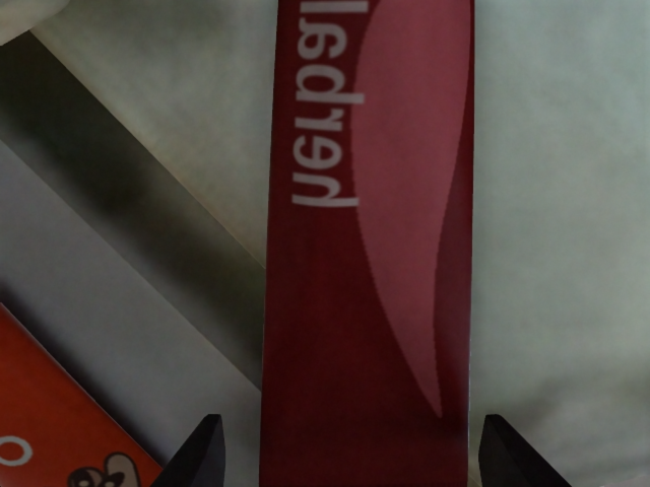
offset fingertips→pixel [444, 307], gripper frame, all three axes
In inches, please. Round it.
1 inch to the right, 1 inch up and 0 inches forward
In the wrist camera image, does the gripper need to move up or down to point straight at pixel [153, 129]?
Up
how much to nudge the hand left or right for pixel [582, 107]
In inches, please. Round it.
2 inches to the right
What lateral offset do the fingertips have to make up to be aligned with pixel [153, 129] in inches? Round it.
2 inches to the left
Tell me how far into the scene pixel [153, 129] sits, measured from the camera. In inches, please. Round it.
~6 inches
Distance from the jaw tips to pixel [582, 107] along the approach axis in inches? Round it.
~1 inch
